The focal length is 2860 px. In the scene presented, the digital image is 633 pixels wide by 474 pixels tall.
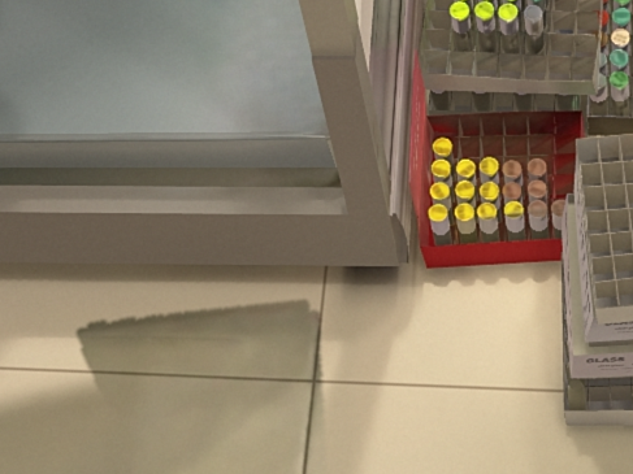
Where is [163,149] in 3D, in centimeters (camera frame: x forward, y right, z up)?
(229.6, -12.3, 7.0)

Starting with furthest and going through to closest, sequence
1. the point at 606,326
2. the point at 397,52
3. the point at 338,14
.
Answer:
the point at 397,52 > the point at 606,326 > the point at 338,14

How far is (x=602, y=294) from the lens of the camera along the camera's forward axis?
218.8 centimetres

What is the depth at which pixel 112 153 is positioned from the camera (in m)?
2.310

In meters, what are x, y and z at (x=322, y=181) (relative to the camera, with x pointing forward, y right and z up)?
(2.314, 0.005, 0.045)

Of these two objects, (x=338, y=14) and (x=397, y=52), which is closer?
(x=338, y=14)

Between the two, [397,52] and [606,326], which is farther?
[397,52]

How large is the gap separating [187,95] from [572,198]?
322 mm

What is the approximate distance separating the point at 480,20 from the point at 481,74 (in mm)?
75

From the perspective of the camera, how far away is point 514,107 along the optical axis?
8.059 ft

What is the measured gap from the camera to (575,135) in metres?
2.423

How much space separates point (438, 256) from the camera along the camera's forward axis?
240.1 cm

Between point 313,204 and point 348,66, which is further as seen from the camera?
point 313,204

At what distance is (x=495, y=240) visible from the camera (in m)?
2.387

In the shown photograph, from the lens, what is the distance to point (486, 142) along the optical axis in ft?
8.000

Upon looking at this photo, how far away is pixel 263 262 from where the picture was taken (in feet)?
7.807

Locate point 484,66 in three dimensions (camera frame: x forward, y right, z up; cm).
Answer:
(240.5, 14.1, 14.4)

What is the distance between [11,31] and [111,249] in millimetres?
199

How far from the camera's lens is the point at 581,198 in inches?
87.64

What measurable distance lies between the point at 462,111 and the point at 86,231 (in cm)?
34.6

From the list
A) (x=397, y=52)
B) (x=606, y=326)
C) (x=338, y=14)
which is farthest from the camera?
(x=397, y=52)

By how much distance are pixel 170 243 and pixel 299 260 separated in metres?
0.107

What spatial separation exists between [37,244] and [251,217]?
0.638 feet
